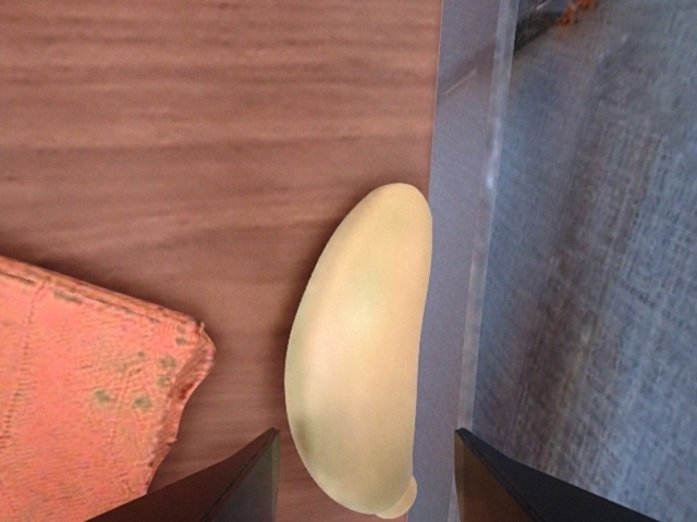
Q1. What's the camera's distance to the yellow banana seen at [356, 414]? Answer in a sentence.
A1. From where the picture was taken, the yellow banana seen at [356, 414] is about 0.148 m away.

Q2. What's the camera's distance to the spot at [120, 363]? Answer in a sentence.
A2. From where the picture was taken, the spot at [120, 363] is about 0.155 m away.

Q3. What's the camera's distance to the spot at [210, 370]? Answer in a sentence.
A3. From where the picture was taken, the spot at [210, 370] is about 0.167 m away.

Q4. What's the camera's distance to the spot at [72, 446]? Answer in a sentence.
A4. From where the picture was taken, the spot at [72, 446] is about 0.163 m away.

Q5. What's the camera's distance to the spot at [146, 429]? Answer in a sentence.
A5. From where the picture was taken, the spot at [146, 429] is about 0.164 m away.

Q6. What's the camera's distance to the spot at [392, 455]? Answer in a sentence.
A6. From where the picture was taken, the spot at [392, 455] is about 0.154 m away.

